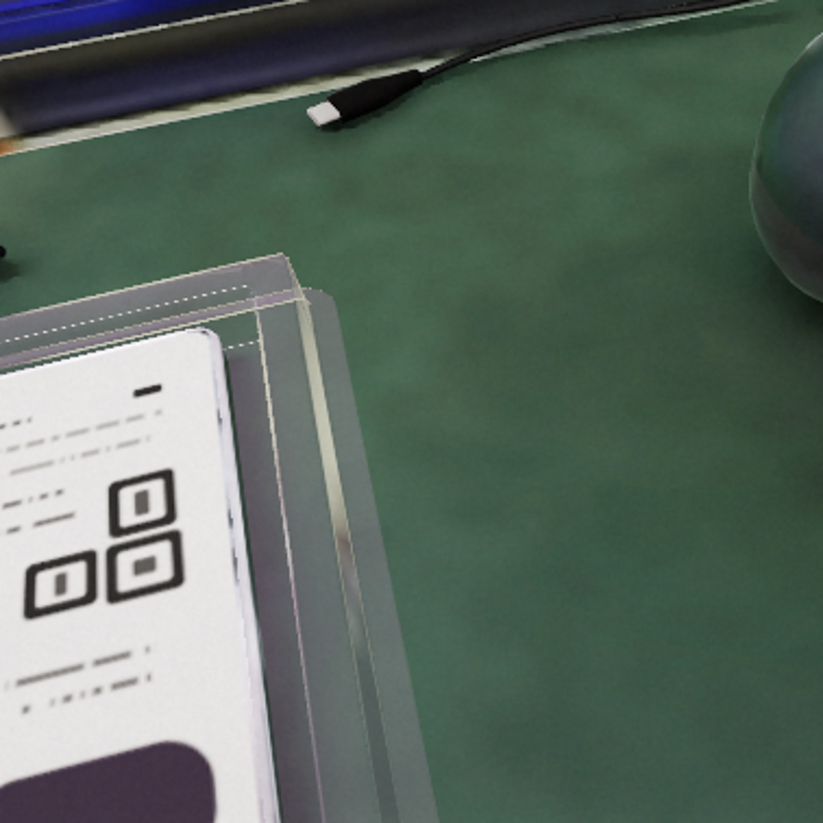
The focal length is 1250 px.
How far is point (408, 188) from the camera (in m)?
0.34
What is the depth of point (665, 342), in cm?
28.9
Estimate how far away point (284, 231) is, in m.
0.34
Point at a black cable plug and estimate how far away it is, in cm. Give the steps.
Pixel: (379, 94)
Edges: (311, 118), (422, 74)
Span in the image = √((422 - 311)² + (118 - 74)²) = 119 px
Physical span ≈ 3.6 cm
Depth = focal length · physical span / span in the image = 1250 · 3.6 / 119 = 37.8 cm
